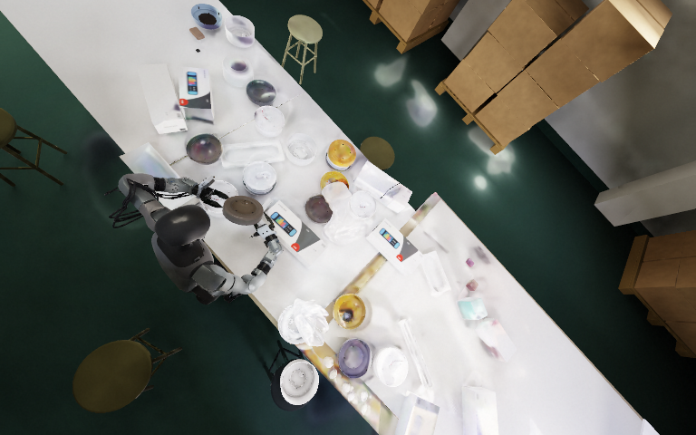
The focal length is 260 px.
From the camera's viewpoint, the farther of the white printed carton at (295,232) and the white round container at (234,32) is the white round container.
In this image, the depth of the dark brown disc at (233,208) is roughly 1.14 m.
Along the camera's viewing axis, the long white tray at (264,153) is 1.51 m out.
